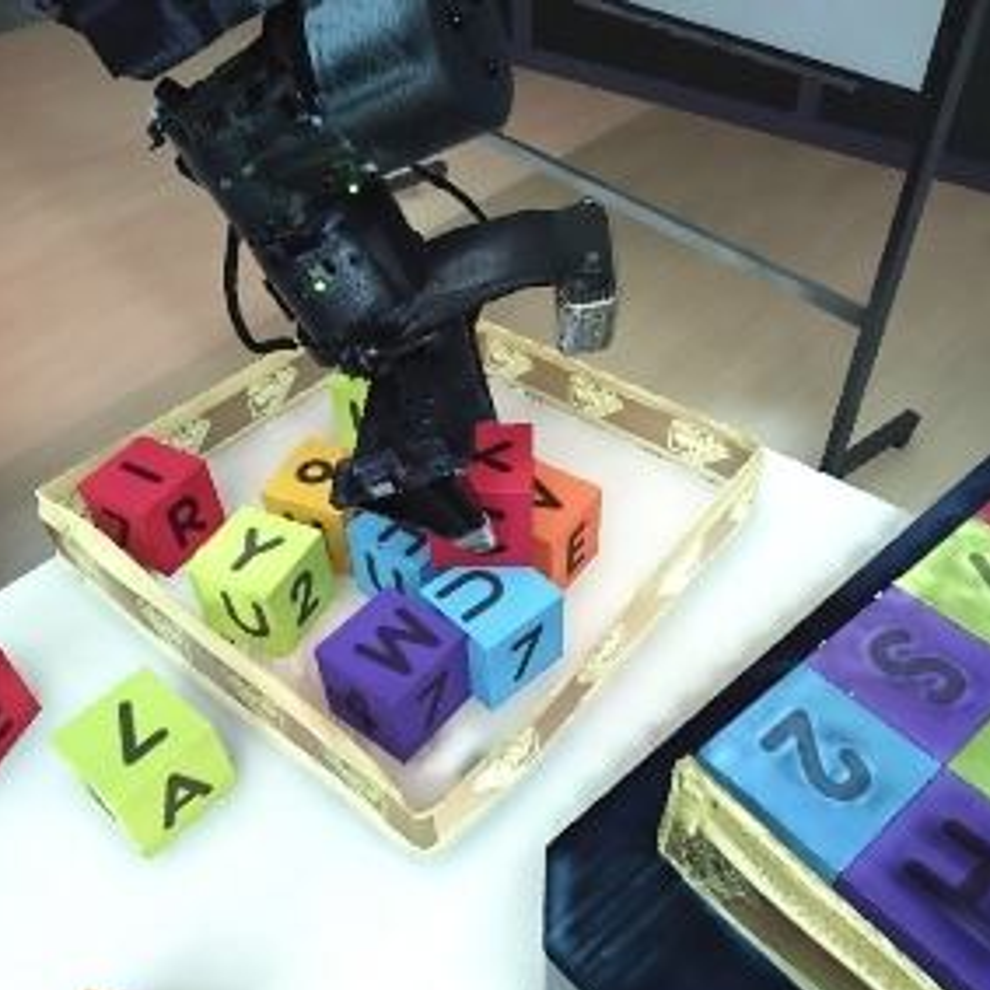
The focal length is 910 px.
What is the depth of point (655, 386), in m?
1.862
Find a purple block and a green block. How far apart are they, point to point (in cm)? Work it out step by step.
Purple block: at (390, 701), depth ≈ 39.3 cm
Green block: at (162, 739), depth ≈ 38.7 cm
Offset across the image ≈ 9.7 cm
Depth offset = 39.3 − 38.7 = 0.6 cm
Straight-line distance = √(offset across the image² + depth offset²) = √(9.7² + 0.6²) = 9.7 cm
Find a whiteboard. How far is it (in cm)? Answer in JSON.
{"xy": [855, 47], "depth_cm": 117.9}
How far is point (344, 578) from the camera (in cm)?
51.3
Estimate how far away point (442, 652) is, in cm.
41.0
